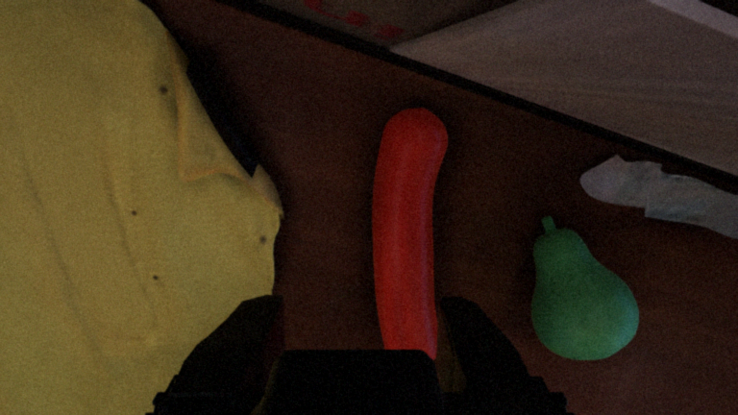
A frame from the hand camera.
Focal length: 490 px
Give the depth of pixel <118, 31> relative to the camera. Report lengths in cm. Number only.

18.1

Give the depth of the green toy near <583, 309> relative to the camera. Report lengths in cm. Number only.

18.6

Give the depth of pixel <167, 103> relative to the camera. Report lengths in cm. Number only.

19.1

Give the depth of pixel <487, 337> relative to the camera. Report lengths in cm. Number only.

12.6

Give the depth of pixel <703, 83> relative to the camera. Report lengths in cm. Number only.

6.3

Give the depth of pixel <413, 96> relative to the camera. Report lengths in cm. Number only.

19.4

